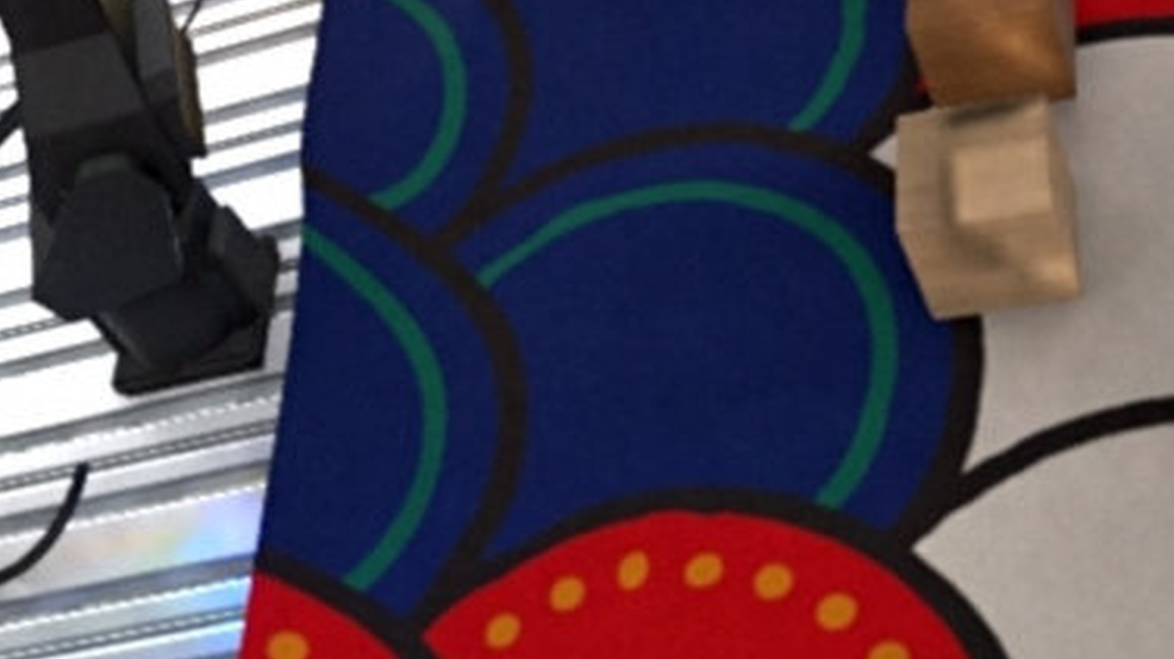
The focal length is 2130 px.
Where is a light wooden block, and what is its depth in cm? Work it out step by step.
Pixel: (956, 210)
Edges: (972, 103), (999, 309)
Span in pixels = √((999 - 972)² + (309 - 103)²) = 208 px
True span ≈ 6.9 cm
Depth = focal length × true span / span in pixels = 2130 × 6.9 / 208 = 70.7 cm
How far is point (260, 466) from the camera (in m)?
0.80
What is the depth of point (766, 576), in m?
0.68
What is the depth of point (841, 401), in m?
0.71
